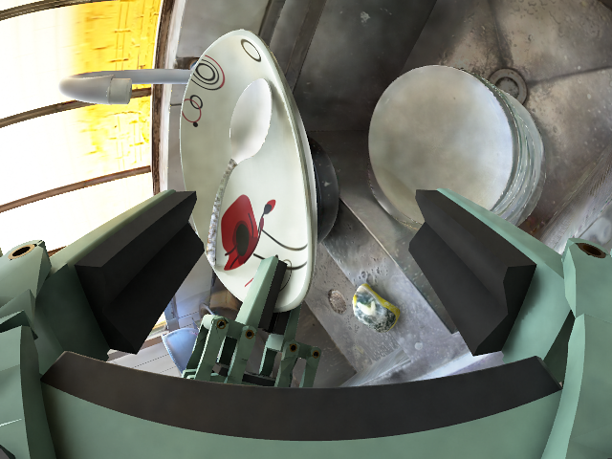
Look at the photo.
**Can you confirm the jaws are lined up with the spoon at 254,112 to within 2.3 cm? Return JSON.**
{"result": false}

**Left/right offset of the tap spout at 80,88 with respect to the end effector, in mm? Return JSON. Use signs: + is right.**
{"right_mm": -179}

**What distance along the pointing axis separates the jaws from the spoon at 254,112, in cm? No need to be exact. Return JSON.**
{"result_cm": 11}

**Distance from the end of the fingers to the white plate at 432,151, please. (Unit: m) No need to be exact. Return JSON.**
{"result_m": 0.42}

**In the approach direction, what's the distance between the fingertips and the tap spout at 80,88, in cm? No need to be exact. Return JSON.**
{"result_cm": 9}

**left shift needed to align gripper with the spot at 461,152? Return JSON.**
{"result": false}

